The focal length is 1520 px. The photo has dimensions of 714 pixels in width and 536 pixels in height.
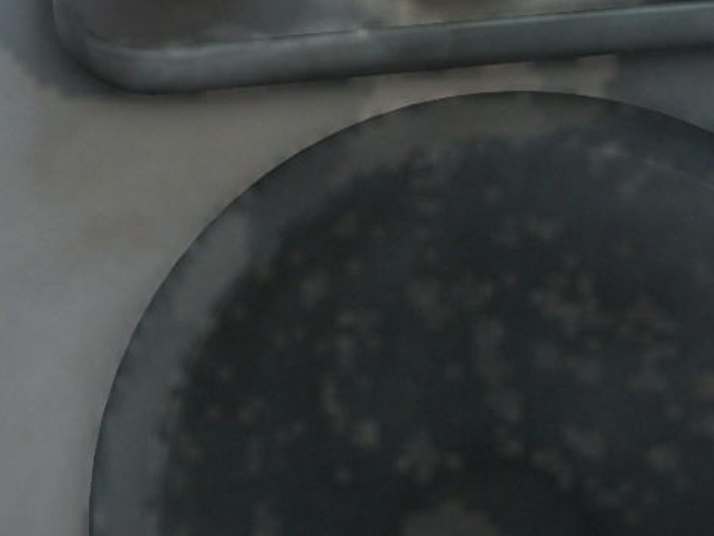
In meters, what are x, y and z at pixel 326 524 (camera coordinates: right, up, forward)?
(-0.006, -0.055, 0.327)

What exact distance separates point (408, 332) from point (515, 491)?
44 mm

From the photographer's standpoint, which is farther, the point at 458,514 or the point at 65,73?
the point at 458,514

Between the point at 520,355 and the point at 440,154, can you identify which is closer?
the point at 440,154

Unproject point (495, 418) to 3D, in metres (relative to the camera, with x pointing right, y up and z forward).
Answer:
(0.031, -0.034, 0.342)

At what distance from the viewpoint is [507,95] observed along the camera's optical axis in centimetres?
30.1

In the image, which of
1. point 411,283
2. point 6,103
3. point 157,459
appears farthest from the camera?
point 411,283

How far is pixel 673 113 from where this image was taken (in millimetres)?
304

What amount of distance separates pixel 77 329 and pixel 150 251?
2.0cm

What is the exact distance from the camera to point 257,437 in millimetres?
315

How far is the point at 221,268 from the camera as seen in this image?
28.5cm

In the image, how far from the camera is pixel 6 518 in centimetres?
26.7

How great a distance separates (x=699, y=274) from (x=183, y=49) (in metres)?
0.12

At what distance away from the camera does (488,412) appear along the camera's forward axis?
341 millimetres

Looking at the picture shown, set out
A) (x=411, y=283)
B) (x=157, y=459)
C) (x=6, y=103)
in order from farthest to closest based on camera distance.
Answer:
(x=411, y=283), (x=6, y=103), (x=157, y=459)

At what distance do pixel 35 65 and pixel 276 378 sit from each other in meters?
0.08

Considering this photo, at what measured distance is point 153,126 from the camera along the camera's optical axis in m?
0.30

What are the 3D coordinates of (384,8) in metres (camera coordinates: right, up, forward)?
(0.005, 0.050, 0.291)

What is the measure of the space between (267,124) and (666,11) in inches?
3.22

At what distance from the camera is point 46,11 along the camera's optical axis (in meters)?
0.30

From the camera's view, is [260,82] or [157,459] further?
[260,82]

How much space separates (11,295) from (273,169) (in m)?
0.06

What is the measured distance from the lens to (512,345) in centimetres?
33.8
